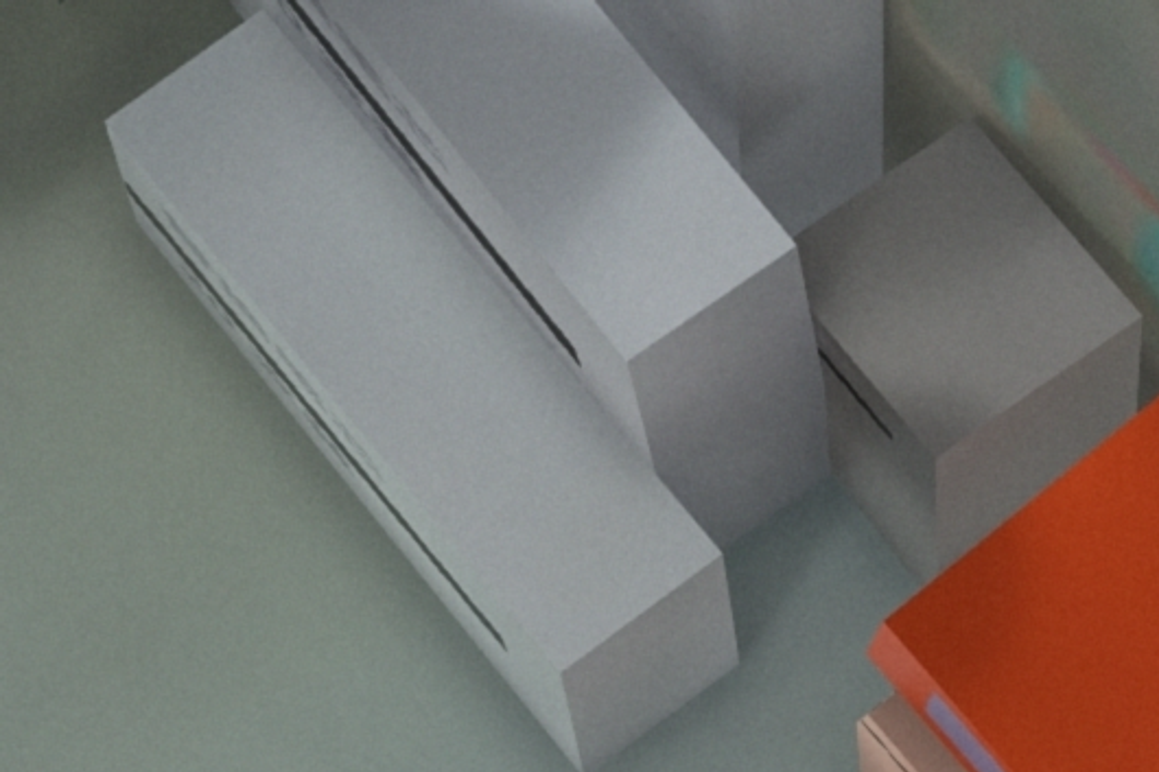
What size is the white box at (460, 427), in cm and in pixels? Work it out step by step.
Physical size: about 13.2 cm
Edges: (175, 71), (683, 704)
Size in the image = sqrt((683 - 175)^2 + (704 - 71)^2) = 812 px
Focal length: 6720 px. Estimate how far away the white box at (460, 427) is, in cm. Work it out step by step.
Depth = focal length * physical size / size in the image = 6720 * 13.2 / 812 = 109.2 cm
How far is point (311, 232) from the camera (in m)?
1.082
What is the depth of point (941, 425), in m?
1.044
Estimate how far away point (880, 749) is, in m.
1.042
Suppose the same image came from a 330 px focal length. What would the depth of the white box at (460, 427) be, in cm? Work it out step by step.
Depth = focal length * physical size / size in the image = 330 * 13.2 / 812 = 5.4 cm
